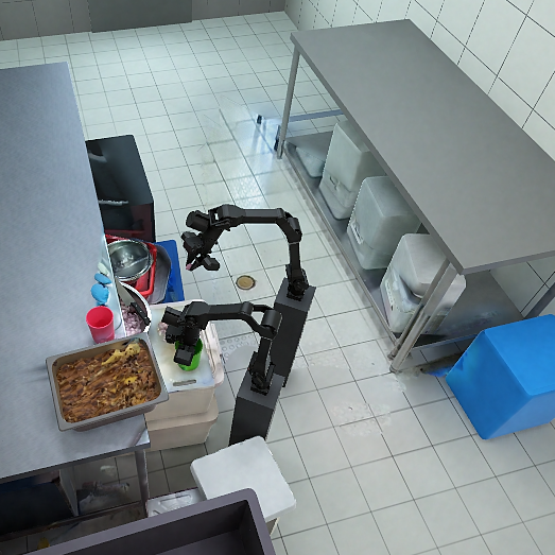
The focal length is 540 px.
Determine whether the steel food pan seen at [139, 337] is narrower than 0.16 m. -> No.
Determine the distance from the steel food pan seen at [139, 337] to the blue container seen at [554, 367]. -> 1.76 m.
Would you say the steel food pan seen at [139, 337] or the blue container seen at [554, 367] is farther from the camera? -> The blue container.
